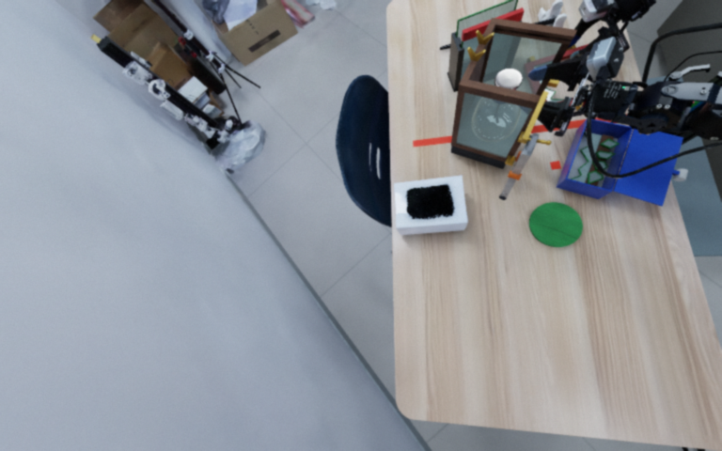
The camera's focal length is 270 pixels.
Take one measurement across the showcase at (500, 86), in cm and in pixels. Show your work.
True size ≈ 14.2 cm
Opposite edges: (464, 74), (545, 102)
Apparent size = √((545 − 464)² + (102 − 74)²) = 86 px
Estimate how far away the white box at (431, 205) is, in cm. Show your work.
True size ≈ 15.3 cm
Opposite edges: (395, 210), (465, 202)
Apparent size = √((465 − 395)² + (210 − 202)²) = 70 px
Distance from the camera = focal length × true size ÷ apparent size = 270 × 15.3 ÷ 70 = 59.0 cm
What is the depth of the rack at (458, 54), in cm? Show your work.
True size ≈ 13.5 cm
Opposite edges: (453, 91), (458, 37)
Apparent size = √((458 − 453)² + (91 − 37)²) = 54 px
Distance from the camera = focal length × true size ÷ apparent size = 270 × 13.5 ÷ 54 = 67.5 cm
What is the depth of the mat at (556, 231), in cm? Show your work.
True size ≈ 10.4 cm
Opposite edges: (556, 202), (556, 247)
Apparent size = 247 − 202 = 45 px
Distance from the camera = focal length × true size ÷ apparent size = 270 × 10.4 ÷ 45 = 62.4 cm
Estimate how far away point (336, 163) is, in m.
1.624
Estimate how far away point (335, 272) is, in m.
1.461
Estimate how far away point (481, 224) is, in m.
0.652
